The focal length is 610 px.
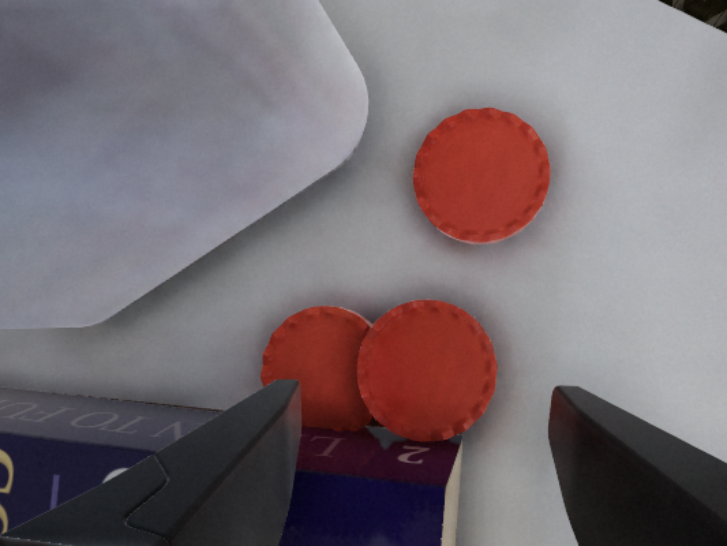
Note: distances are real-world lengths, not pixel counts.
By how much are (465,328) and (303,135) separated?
5.7 cm

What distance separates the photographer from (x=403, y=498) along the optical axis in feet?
0.39

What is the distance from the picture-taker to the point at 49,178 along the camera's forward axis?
89 millimetres

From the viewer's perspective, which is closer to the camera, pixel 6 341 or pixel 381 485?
pixel 381 485

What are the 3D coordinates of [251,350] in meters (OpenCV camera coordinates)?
(-0.029, 0.020, 0.159)

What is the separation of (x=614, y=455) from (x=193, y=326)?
0.12 meters

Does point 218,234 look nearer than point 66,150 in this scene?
No

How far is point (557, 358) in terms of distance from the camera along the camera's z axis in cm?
14.1

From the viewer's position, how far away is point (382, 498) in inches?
4.70

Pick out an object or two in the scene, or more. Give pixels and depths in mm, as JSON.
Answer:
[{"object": "red chip", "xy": [412, 363], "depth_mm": 139}]

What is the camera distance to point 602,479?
8.3cm

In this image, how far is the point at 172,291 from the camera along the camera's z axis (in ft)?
0.54

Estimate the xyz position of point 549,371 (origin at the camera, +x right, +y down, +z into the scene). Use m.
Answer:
(0.043, 0.023, 0.141)

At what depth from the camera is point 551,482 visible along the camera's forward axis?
0.14 meters

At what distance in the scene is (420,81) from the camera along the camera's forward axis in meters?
0.15

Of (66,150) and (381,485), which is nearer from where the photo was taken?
(66,150)

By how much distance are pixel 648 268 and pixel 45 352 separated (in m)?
0.16

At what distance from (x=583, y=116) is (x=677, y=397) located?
0.224 feet
